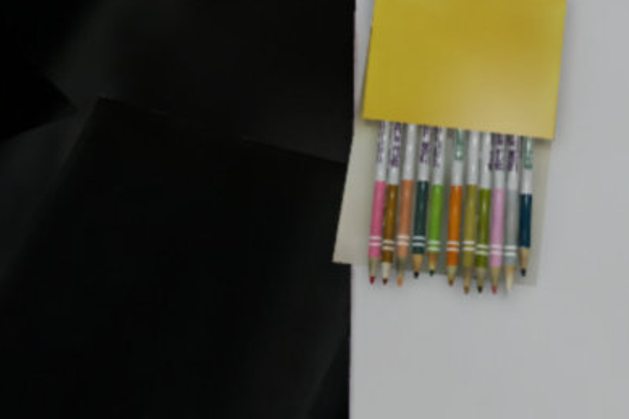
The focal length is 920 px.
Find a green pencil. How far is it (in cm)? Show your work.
Position in the image: (434, 222)
Edge pixels: (431, 276), (441, 126)
Apparent span = √((441 - 431)² + (276 - 126)²) = 150 px
Actual span ≈ 9.0 cm
Depth = focal length × actual span / apparent span = 920 × 9.0 / 150 = 55.2 cm
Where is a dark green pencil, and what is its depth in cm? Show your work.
Position in the image: (422, 203)
Edge pixels: (416, 277), (427, 124)
Apparent span = √((427 - 416)² + (277 - 124)²) = 153 px
Actual span ≈ 9.2 cm
Depth = focal length × actual span / apparent span = 920 × 9.2 / 153 = 55.3 cm
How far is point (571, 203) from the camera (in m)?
0.551
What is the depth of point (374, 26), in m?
0.588
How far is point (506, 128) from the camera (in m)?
0.558
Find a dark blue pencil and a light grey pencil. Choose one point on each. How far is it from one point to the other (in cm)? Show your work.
Dark blue pencil: at (529, 160), depth ≈ 55.3 cm
Light grey pencil: at (510, 186), depth ≈ 54.9 cm
Difference in the image plane ≈ 1.9 cm
Depth difference = 55.3 - 54.9 = 0.4 cm
Distance = √(difference in the image plane² + depth difference²) = √(1.9² + 0.4²) = 1.9 cm
